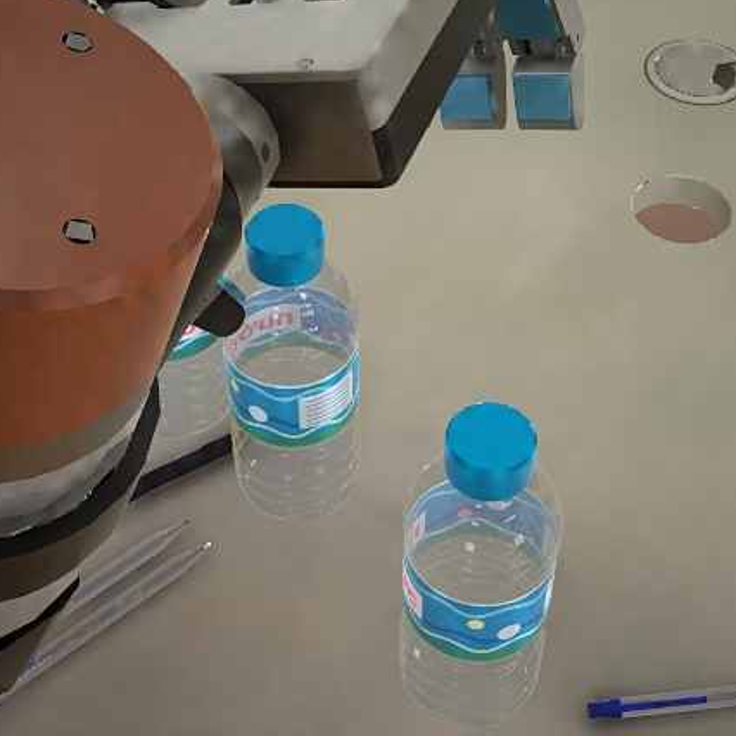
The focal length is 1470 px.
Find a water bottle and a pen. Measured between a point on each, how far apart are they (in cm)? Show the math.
Water bottle: at (304, 453), depth ≈ 62.9 cm
Pen: at (31, 669), depth ≈ 61.2 cm
Offset in the image plane ≈ 14.4 cm
Depth offset = 62.9 − 61.2 = 1.7 cm
Straight-line distance = √(offset in the image plane² + depth offset²) = √(14.4² + 1.7²) = 14.5 cm
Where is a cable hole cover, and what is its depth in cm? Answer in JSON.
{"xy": [702, 63], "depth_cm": 89.5}
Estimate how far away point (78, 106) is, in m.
0.222
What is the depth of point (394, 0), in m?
0.404
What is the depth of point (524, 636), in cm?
54.8
